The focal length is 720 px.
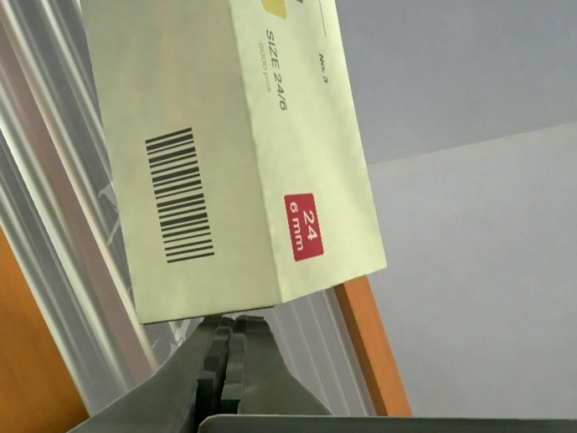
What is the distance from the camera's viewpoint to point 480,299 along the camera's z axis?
1.342ft

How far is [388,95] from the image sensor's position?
51.6cm

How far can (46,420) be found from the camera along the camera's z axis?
4.51 inches

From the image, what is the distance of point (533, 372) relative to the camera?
0.355 m

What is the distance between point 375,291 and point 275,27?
0.331 meters

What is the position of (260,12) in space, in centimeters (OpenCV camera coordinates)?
(-0.5, -3.8, 13.7)

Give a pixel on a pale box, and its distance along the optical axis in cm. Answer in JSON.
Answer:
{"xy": [214, 130], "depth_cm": 13.1}

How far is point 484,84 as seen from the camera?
490mm

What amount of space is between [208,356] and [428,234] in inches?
14.81

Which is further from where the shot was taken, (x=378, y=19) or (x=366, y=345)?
(x=378, y=19)

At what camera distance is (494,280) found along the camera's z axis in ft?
1.360

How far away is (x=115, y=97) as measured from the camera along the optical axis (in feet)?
0.465

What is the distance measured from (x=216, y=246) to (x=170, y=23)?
0.138 ft

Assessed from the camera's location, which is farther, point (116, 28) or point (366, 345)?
point (366, 345)

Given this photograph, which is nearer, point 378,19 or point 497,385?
point 497,385

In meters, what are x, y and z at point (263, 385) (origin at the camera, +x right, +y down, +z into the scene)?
(-0.004, 0.024, 0.101)

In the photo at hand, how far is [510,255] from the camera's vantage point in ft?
1.394
